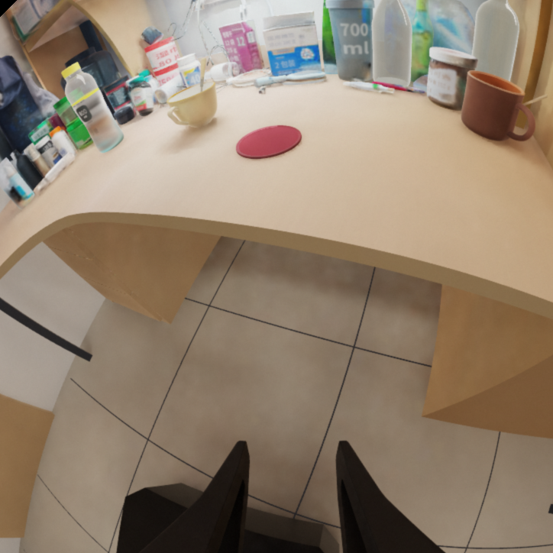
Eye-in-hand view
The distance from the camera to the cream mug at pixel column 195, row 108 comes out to 16 in.
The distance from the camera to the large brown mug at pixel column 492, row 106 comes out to 10 in.
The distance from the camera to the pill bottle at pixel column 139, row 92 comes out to 22 in.
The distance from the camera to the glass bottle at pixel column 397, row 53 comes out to 15 in.
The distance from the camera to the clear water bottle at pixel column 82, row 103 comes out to 16 in.
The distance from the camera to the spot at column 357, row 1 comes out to 13 in.
